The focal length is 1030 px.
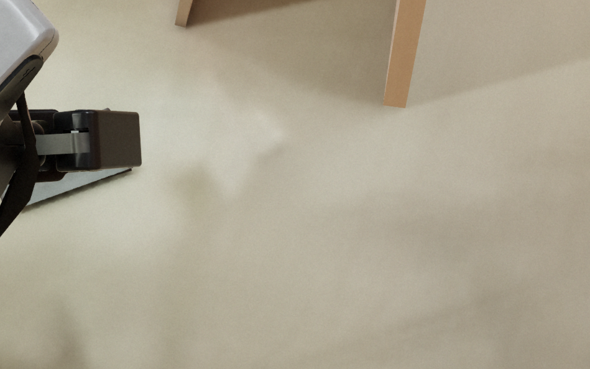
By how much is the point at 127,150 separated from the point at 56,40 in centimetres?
12.1

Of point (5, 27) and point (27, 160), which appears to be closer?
point (5, 27)

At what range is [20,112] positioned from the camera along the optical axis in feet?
1.44

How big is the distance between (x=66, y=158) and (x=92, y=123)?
0.02 m

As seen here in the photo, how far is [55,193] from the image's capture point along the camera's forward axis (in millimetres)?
768

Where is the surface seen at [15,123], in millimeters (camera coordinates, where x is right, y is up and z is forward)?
(-124, 27, 459)

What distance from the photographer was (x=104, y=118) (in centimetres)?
46.8

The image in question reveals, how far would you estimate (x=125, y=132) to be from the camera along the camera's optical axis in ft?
1.61

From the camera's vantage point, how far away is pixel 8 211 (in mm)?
476

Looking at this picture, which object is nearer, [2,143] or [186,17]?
[2,143]

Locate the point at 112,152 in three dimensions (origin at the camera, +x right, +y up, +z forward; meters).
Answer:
(-0.084, 0.015, 0.476)

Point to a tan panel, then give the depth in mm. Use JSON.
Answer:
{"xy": [184, 4], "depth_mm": 838}

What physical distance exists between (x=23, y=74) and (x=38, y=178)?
127 millimetres

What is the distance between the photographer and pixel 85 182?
77.4cm

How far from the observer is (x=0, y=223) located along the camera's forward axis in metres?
0.48

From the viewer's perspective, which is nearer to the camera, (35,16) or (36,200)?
(35,16)

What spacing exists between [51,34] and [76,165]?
100mm

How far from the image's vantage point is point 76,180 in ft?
2.54
